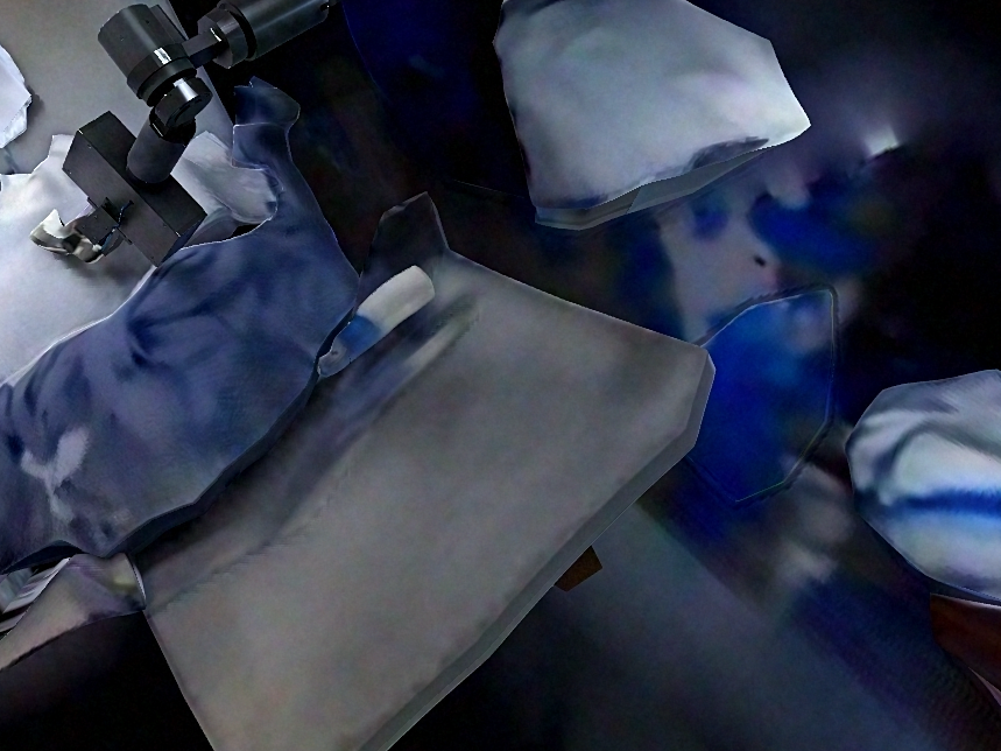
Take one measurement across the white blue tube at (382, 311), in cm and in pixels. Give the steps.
Physical size ≈ 15.2 cm
Opposite edges: (337, 346), (428, 276)
Apparent size = sqrt((428 - 337)^2 + (346 - 276)^2) = 115 px
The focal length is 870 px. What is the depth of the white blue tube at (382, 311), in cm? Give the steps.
Distance = focal length * physical size / apparent size = 870 * 15.2 / 115 = 115.0 cm
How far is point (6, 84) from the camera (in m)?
1.08
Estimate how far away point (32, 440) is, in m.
1.00
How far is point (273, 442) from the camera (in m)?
1.15
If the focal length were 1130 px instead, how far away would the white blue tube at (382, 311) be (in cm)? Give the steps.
Distance = focal length * physical size / apparent size = 1130 * 15.2 / 115 = 149.4 cm
